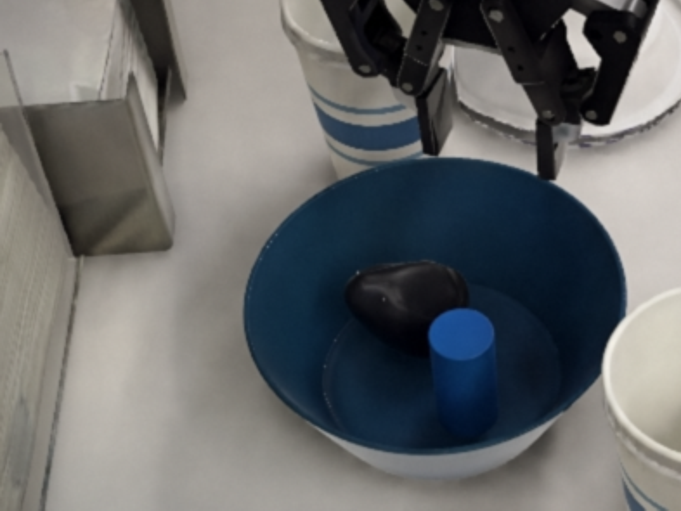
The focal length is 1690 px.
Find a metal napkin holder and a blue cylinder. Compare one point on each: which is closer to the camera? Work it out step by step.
Metal napkin holder: at (113, 148), depth ≈ 83.3 cm
Blue cylinder: at (466, 354), depth ≈ 75.1 cm
Compare the depths: 75.1 < 83.3
Closer: blue cylinder
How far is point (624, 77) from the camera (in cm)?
65.3
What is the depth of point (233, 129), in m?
0.95
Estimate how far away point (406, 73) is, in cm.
69.7
